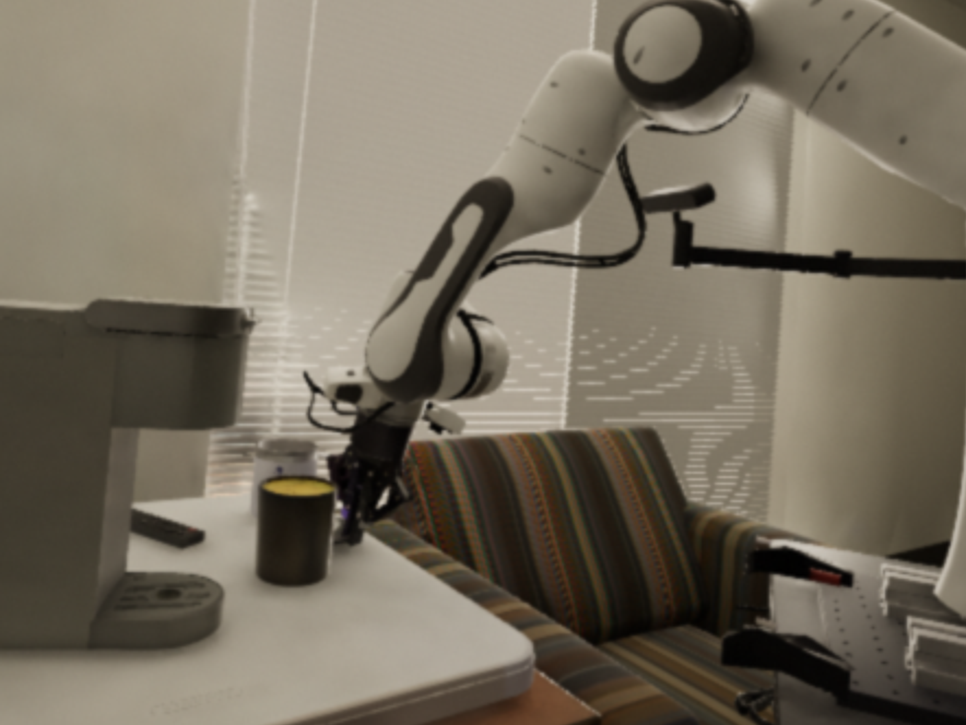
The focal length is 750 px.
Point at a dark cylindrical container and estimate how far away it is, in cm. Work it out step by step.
Pixel: (298, 507)
Edges: (292, 587), (299, 474)
Apparent span = sqrt((299 - 292)^2 + (587 - 474)^2) = 113 px
Physical span ≈ 13.2 cm
Distance = focal length * physical span / apparent span = 750 * 13.2 / 113 = 87.6 cm
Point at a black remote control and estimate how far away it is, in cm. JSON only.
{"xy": [149, 520], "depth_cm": 96.5}
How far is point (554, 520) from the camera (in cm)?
131.6
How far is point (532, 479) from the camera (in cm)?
134.4
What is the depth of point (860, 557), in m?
0.891
